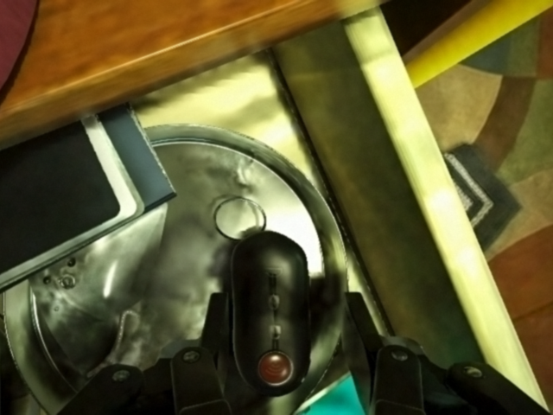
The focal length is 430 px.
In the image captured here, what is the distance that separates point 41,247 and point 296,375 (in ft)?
0.349

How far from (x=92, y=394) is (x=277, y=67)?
0.149 m

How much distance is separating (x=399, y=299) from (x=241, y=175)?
0.278ft

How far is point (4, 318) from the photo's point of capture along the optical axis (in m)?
0.151

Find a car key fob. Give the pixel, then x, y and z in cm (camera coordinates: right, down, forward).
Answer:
[259, 285], at (-0.7, 3.1, 17.1)

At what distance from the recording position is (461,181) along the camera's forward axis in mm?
1278

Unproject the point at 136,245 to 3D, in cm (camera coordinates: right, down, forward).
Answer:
(-5.7, 1.6, 17.3)

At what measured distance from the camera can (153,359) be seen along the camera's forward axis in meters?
0.182

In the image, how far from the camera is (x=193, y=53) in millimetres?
71

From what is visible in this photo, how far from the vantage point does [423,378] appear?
0.402 ft

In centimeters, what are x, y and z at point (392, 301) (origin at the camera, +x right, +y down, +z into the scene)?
(4.9, 4.0, 18.4)

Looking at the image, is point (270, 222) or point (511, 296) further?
point (511, 296)

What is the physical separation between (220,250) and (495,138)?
133.8 cm

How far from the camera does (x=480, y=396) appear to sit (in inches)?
4.32

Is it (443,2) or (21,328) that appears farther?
(21,328)

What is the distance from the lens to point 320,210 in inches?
7.19

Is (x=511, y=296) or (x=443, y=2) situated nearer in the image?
(x=443, y=2)

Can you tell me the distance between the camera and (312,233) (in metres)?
0.196
